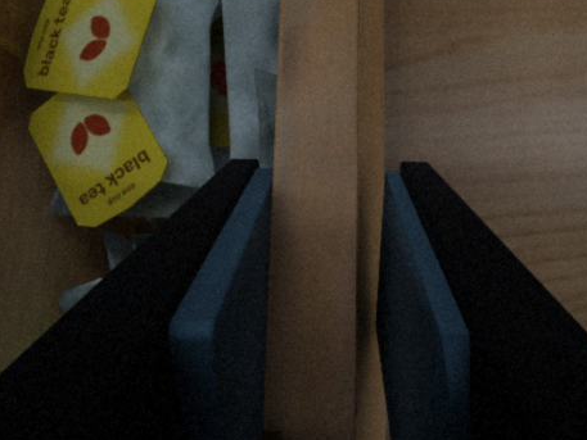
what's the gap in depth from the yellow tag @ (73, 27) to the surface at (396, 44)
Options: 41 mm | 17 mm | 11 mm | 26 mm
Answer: 41 mm
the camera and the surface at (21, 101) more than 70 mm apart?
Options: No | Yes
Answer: Yes
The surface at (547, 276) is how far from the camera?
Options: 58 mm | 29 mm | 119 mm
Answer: 119 mm
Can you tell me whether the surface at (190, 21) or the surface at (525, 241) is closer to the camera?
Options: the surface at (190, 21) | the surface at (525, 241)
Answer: the surface at (190, 21)
